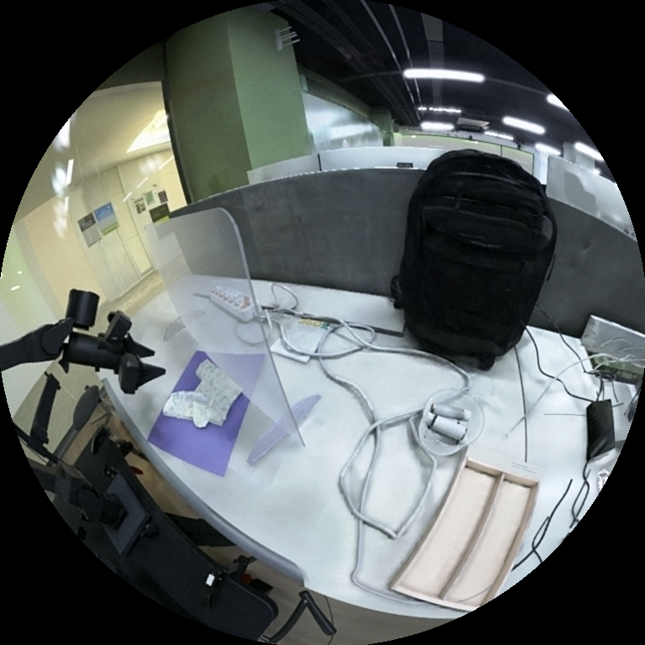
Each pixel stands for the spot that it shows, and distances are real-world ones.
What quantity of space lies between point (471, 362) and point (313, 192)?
628mm

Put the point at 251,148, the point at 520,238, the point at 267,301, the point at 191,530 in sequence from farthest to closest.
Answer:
1. the point at 251,148
2. the point at 267,301
3. the point at 191,530
4. the point at 520,238

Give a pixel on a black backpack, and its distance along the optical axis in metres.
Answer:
(463, 287), 0.412 metres

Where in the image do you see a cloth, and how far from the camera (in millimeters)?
[209,399], 471 millimeters

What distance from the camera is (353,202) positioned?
563mm

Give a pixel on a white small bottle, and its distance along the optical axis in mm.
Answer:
(436, 423), 310 mm

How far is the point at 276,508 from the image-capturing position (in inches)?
11.29

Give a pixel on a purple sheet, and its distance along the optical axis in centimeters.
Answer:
(199, 451), 37.5 centimeters

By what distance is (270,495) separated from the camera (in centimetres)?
30.7

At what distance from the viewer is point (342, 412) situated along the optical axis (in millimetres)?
427

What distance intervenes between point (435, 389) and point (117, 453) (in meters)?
0.809

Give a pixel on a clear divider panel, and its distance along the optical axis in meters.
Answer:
(190, 245), 0.243 meters

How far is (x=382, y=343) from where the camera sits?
1.832 ft

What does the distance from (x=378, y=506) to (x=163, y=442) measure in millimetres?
486

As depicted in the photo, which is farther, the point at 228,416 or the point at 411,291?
the point at 411,291

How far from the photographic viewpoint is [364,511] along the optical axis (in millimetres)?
270

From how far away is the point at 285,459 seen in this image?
14.21 inches

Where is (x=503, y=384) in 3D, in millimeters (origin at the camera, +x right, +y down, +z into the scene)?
(424, 144, 391)

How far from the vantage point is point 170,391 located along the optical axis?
51.0 cm

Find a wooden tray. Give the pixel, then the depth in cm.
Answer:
[474,506], 22.3 cm

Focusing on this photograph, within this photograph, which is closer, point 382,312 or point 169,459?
point 169,459

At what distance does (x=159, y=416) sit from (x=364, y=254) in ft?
2.464

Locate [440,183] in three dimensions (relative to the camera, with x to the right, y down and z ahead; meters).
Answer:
(0.220, -0.260, 0.322)
